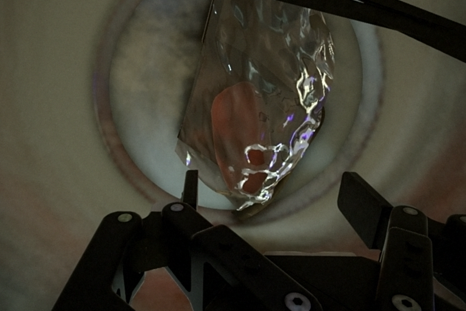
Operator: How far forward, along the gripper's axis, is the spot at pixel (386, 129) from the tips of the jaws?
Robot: The spot at pixel (386, 129) is 4.8 cm ahead.
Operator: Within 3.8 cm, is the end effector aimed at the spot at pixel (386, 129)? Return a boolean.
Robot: False
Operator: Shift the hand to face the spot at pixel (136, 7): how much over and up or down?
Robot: It needs 7.7 cm left and 9.2 cm up.
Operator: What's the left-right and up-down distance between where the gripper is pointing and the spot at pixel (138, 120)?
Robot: Jog 8.2 cm left and 1.7 cm up.
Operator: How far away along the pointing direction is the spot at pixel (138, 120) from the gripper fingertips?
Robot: Roughly 6.2 cm.
